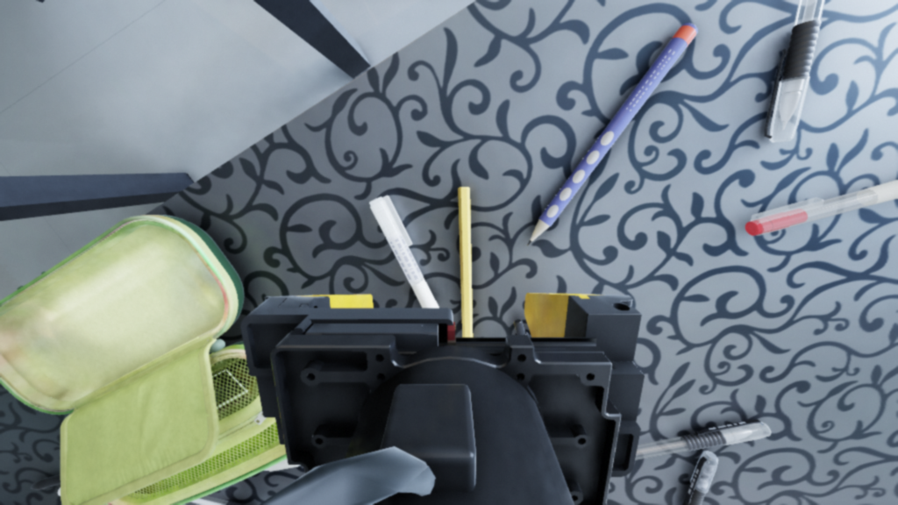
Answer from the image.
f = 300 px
**Question:** Does aligning the hand with the blue dotted pencil located at x=676, y=47 involve moving right? Yes or no?
**Answer:** Yes

**Question:** In order to align with the pen located at x=759, y=225, should the arm translate left or right?
**Answer:** right

**Question:** Forward gap along the approach axis between gripper tips and the yellow pencil located at x=465, y=218? I need it in centimetres.
**Answer:** 3.6

**Question:** How should the TCP move vertically in its camera image, up or down, to point straight at the clear pen located at x=808, y=13?
**Answer:** up

**Question:** How much higher or lower than the tool line is the yellow pencil located at x=465, y=218, as seen by the wrist camera? I need it in centimetres.
**Answer:** up by 4.9

**Question:** Determine if the end effector, advanced 7 cm along its pointing direction, would still be short of the slim white cylinder located at x=388, y=224. Yes or no?
**Answer:** No

**Question:** Report fingertip-to-surface at x=719, y=73 range. I need it in centimetres.
**Answer:** 21.8

